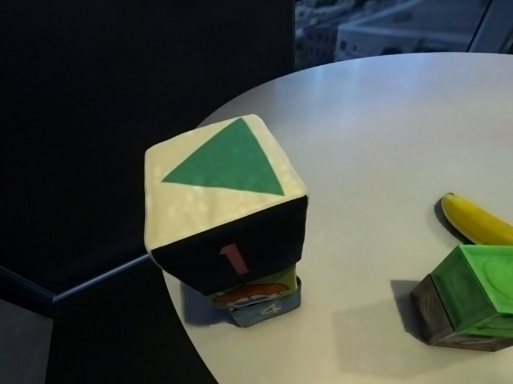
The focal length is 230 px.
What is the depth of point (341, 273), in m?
0.301
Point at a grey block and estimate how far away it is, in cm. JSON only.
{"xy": [441, 337], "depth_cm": 21.4}
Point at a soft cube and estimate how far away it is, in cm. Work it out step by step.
Location: (242, 177)
Edge pixels: (144, 231), (301, 179)
Apparent span = √((301 - 144)² + (231 - 179)²) = 165 px
True span ≈ 7.7 cm
Distance from the camera = focal length × true span / apparent span = 230 × 7.7 / 165 = 10.7 cm
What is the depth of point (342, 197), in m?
0.386
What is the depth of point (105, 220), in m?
1.033
